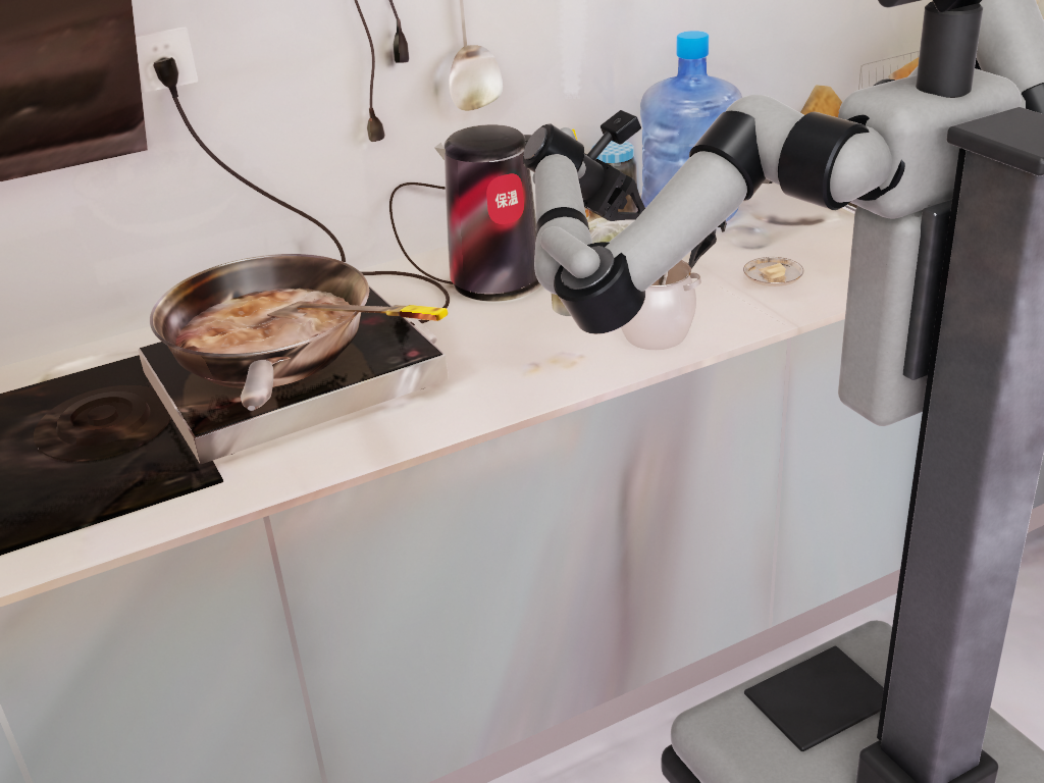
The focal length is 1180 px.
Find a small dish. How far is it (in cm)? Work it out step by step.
Location: (750, 270)
Endpoints: (743, 271), (804, 271)
Apparent size = 804 - 743 = 61 px
Physical size: about 10.0 cm
Distance = focal length * physical size / apparent size = 1180 * 10.0 / 61 = 193.4 cm
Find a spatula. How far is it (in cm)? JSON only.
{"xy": [426, 313], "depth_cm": 156.1}
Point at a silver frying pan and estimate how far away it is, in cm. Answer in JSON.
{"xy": [241, 296], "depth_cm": 181.6}
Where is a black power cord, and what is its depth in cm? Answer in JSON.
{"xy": [168, 69], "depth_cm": 176.7}
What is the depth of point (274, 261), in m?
1.819
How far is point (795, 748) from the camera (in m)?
1.856
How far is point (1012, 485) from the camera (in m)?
1.414
